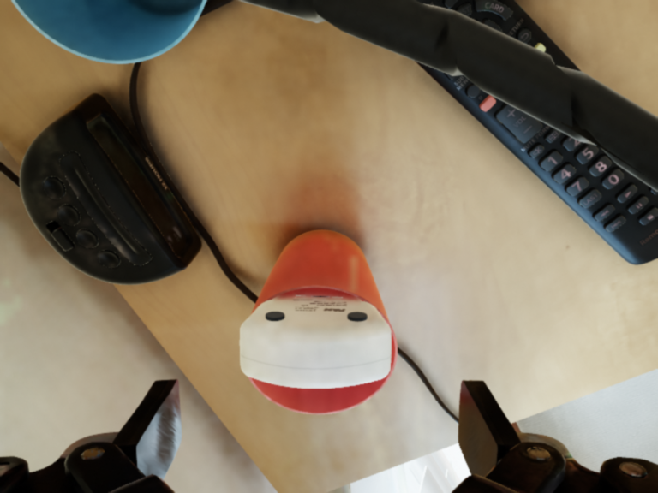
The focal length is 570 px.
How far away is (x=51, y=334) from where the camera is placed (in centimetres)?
32.3

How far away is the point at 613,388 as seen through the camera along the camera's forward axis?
1370mm

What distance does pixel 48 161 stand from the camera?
0.279 meters

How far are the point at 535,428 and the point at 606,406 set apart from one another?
17.7 cm

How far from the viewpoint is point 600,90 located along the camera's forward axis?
0.309 feet

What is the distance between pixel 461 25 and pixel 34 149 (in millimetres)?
246

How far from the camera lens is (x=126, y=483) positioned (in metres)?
0.119

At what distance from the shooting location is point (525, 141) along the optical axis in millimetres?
292

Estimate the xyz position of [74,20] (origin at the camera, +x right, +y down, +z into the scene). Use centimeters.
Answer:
(-10.4, -9.3, 23.5)

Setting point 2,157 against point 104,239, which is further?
point 2,157

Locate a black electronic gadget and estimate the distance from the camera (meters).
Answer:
(104, 201), 0.285 meters

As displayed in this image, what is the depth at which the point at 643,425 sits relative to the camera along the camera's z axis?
4.674ft

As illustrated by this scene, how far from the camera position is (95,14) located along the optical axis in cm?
25.0

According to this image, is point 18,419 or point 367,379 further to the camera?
point 18,419

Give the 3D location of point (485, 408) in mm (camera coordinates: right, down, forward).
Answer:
(42, 44, 155)

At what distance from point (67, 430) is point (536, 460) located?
25.9 cm

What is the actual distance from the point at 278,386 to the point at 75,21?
0.193 metres

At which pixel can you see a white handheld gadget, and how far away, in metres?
(349, 355), 0.224 metres

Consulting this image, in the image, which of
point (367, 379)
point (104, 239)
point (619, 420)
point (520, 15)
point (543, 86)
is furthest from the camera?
point (619, 420)

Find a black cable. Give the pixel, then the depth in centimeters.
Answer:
(132,101), 29.8 centimeters
